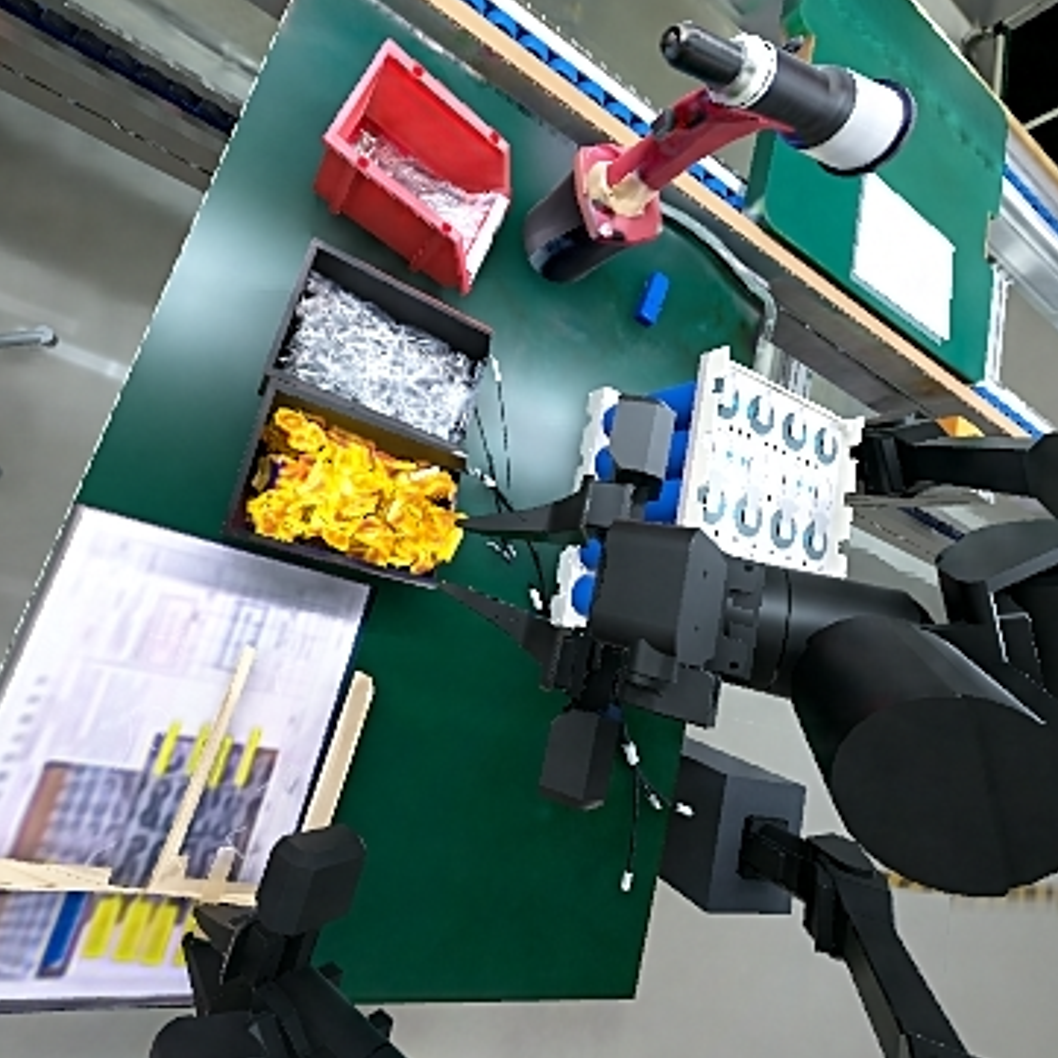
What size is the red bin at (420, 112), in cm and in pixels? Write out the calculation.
Real span ≈ 15.7 cm
Edge pixels: (340, 111), (499, 225)
Span in the image = √((499 - 340)² + (225 - 111)²) = 196 px
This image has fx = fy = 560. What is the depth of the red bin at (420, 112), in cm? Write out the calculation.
Depth = focal length · real span / span in the image = 560 · 15.7 / 196 = 44.9 cm
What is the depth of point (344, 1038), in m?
0.278
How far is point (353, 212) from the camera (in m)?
0.463
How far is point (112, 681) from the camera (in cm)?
37.6
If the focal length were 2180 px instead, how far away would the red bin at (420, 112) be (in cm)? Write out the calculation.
Depth = focal length · real span / span in the image = 2180 · 15.7 / 196 = 174.6 cm
